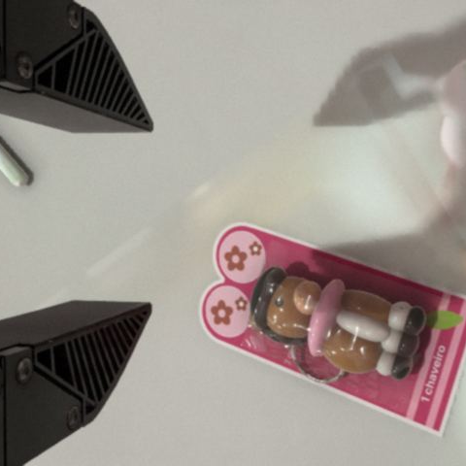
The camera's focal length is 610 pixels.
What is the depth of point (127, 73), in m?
0.172
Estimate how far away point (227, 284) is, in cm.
29.8
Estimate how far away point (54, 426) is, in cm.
13.8
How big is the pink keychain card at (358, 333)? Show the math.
Actual size ≈ 12.7 cm
Edge pixels: (209, 284), (463, 369)
Size in pixels = √((463 - 209)² + (369 - 284)²) = 268 px
